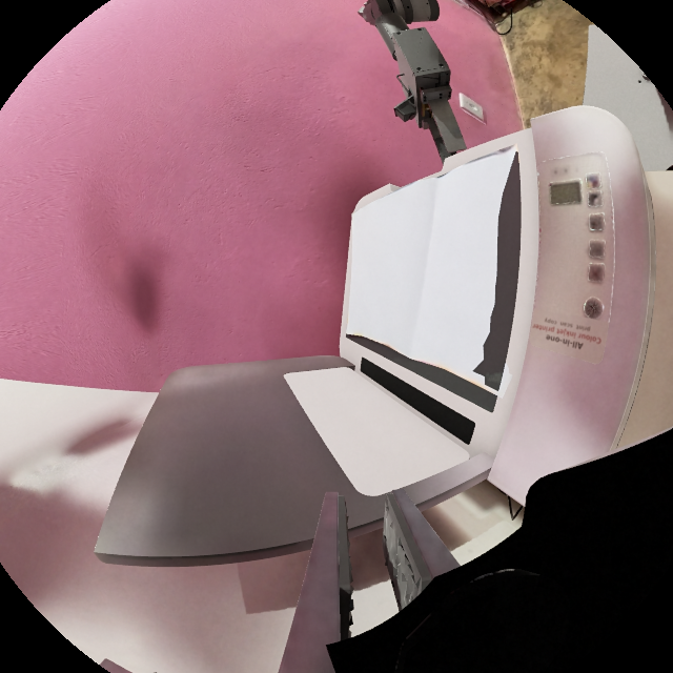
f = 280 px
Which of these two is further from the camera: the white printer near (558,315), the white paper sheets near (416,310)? white paper sheets
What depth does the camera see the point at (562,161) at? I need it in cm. 11.6
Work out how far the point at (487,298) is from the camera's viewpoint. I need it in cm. 20.4
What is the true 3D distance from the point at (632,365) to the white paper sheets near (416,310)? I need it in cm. 21.9
